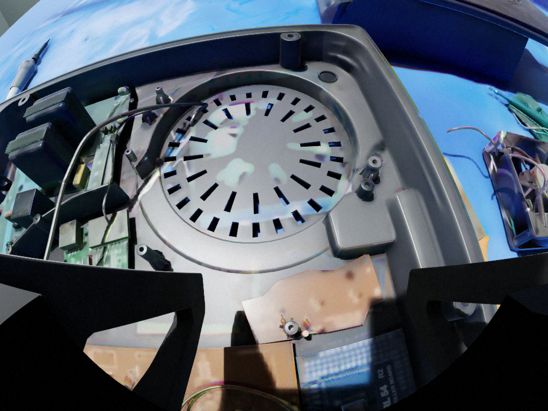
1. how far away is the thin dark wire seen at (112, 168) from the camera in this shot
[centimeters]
12.8 centimeters
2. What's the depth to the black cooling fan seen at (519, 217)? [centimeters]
13.3 centimeters
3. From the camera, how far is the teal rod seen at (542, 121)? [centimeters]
17.7 centimeters
